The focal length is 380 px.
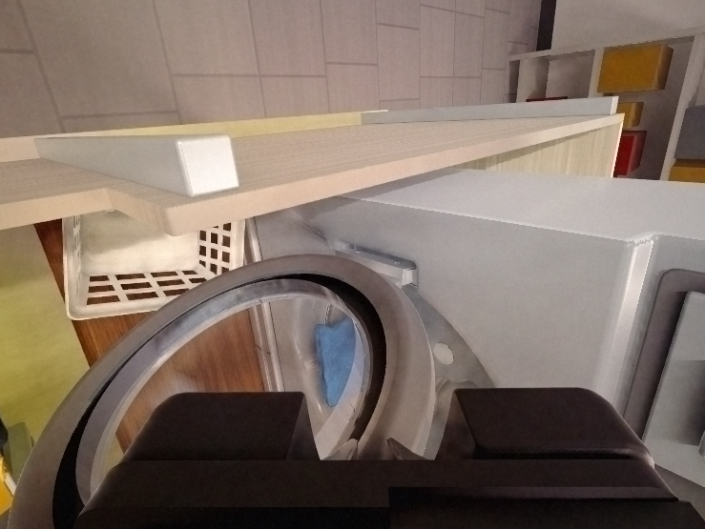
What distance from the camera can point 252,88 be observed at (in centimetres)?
130.9

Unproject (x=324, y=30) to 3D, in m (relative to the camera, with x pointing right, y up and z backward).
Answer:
(-0.106, 0.898, -1.456)

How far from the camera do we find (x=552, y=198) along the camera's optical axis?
9.62 inches

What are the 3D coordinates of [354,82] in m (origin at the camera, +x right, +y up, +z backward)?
(0.009, 0.776, -1.611)

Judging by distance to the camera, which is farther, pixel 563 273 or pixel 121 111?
pixel 121 111

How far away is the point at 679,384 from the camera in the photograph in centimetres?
17.9

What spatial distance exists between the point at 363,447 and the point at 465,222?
138 mm

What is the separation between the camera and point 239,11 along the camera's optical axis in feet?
4.018

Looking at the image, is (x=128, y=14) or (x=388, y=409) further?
(x=128, y=14)

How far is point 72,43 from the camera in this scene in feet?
3.154

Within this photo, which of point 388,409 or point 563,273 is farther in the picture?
point 563,273

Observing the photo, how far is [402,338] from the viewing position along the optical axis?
198 mm

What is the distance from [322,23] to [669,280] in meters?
1.593

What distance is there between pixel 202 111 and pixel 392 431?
1294mm

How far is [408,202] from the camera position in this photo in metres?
0.262

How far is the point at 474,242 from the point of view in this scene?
224mm

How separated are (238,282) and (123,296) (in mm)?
112
